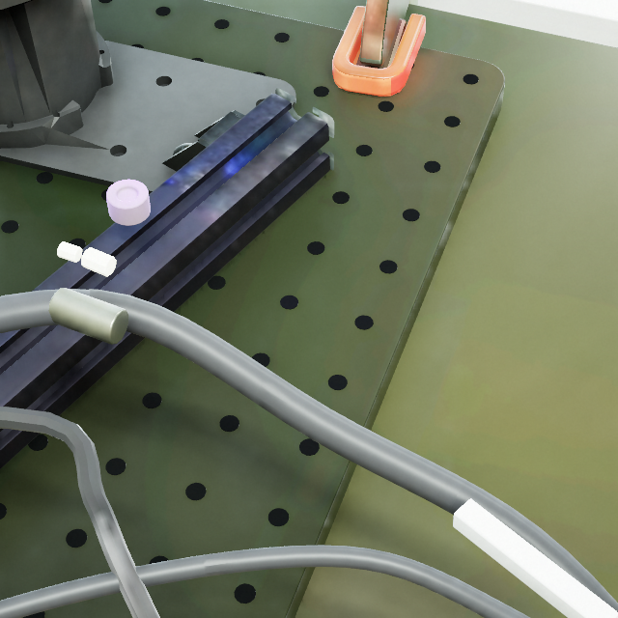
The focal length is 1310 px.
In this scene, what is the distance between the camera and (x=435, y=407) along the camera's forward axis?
0.41m

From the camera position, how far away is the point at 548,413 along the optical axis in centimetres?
40.8

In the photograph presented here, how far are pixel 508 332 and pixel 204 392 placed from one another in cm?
10.4

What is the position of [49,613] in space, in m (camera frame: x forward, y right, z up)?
(0.351, -0.070, -0.082)

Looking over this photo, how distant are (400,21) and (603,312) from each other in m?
0.15

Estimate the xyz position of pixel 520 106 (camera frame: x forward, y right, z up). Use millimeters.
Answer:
(502, 81, 78)

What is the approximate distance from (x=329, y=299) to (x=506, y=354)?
60 millimetres

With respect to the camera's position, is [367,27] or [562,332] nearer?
[562,332]

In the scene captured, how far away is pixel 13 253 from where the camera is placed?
1.433ft

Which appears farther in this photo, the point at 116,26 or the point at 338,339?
the point at 116,26

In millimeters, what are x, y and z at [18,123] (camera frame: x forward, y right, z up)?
(460, -102, 65)

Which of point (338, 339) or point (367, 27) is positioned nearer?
point (338, 339)

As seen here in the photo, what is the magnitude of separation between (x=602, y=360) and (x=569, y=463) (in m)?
0.04

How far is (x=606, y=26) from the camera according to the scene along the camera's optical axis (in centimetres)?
56.6

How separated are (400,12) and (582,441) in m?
0.19

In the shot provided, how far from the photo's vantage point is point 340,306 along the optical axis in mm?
420

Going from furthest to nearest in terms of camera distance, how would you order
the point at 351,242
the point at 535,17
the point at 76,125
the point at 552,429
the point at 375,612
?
the point at 535,17 → the point at 76,125 → the point at 351,242 → the point at 552,429 → the point at 375,612

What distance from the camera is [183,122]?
0.47 metres

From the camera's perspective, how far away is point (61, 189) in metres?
0.46

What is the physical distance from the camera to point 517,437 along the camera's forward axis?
0.40m

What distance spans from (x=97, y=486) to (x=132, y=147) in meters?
0.20

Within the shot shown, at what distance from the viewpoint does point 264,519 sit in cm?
36.9

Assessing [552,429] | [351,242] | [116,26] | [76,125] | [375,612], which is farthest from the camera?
[116,26]
